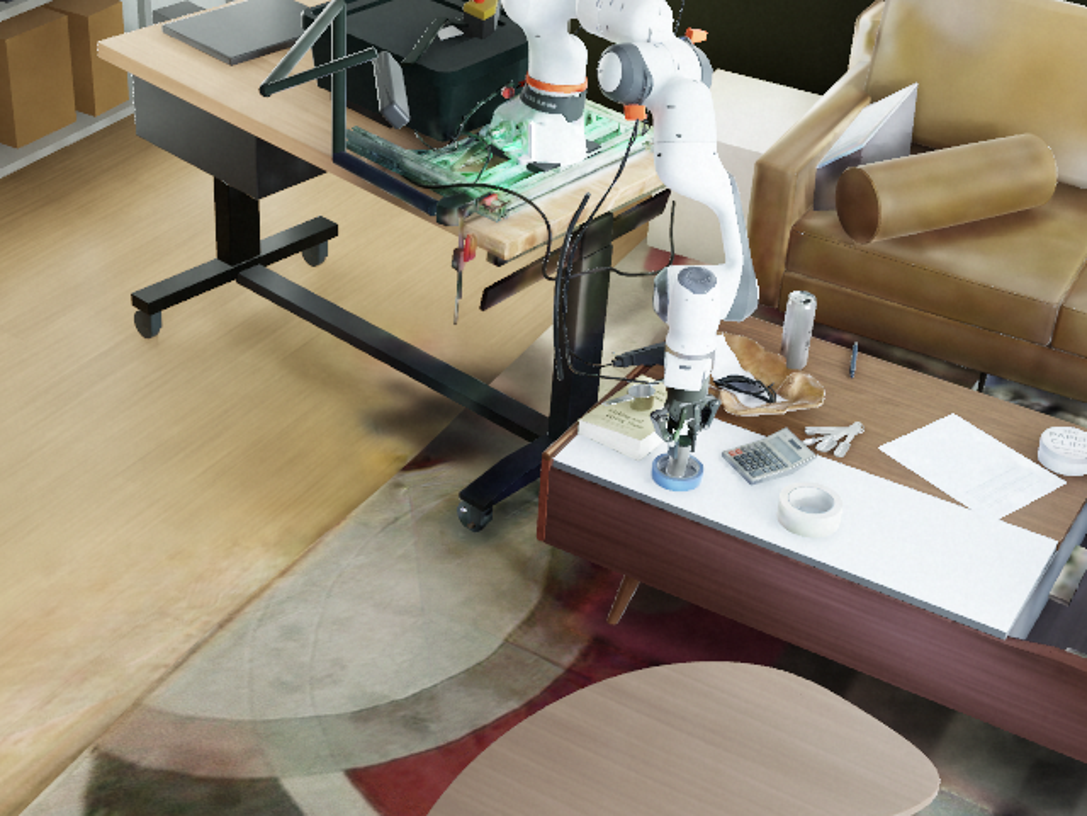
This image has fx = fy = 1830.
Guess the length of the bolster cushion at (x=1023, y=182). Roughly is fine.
0.5 meters
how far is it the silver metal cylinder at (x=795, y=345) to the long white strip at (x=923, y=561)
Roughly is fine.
0.6 meters
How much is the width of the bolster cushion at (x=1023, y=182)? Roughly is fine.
0.2 meters
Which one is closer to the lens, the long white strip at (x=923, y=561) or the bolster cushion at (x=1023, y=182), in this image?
the long white strip
